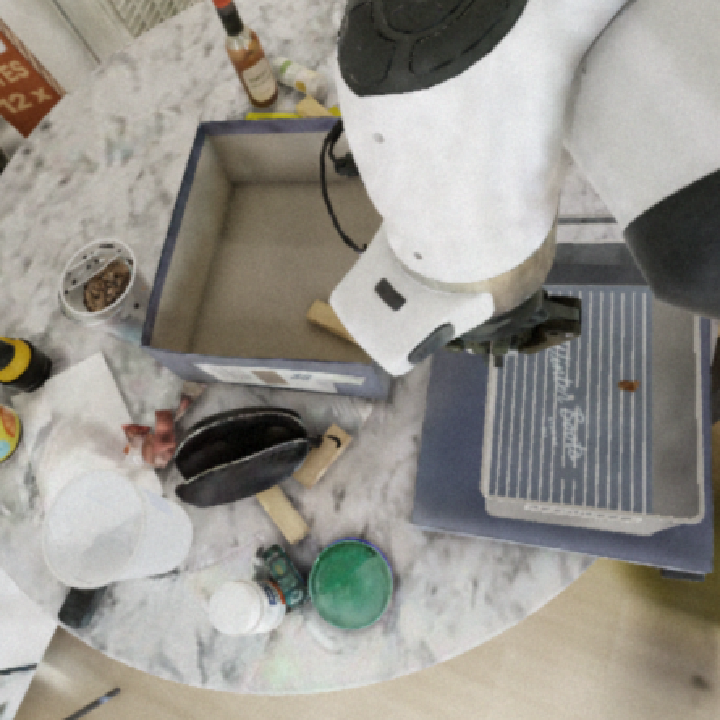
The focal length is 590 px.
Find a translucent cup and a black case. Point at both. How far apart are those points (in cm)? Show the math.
Translucent cup: pixel (91, 529), depth ≈ 66.1 cm
Black case: pixel (224, 455), depth ≈ 69.0 cm
Difference across the image ≈ 16.4 cm
Depth difference = 69.0 - 66.1 = 2.9 cm
Straight-line distance = √(difference across the image² + depth difference²) = √(16.4² + 2.9²) = 16.7 cm
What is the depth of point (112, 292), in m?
0.71
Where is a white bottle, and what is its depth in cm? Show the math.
Pixel: (237, 604)
Edge pixels: (242, 579), (251, 634)
Span in the image = √((251 - 242)² + (634 - 579)²) = 56 px
Real span ≈ 5.2 cm
Depth = focal length × real span / span in the image = 590 × 5.2 / 56 = 54.8 cm
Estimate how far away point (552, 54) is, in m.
0.20
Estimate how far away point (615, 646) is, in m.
1.19
